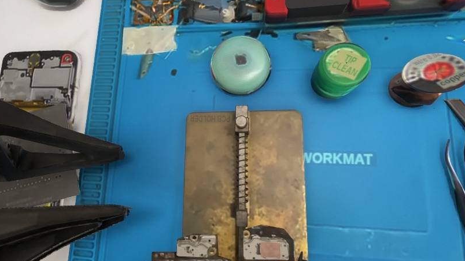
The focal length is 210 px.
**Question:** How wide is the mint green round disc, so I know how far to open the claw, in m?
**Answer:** 0.045 m.

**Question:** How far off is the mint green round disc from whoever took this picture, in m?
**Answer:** 0.150 m.

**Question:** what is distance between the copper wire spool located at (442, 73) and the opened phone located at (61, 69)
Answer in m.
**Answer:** 0.276 m.

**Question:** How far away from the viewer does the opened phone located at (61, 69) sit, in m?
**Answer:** 0.178 m.

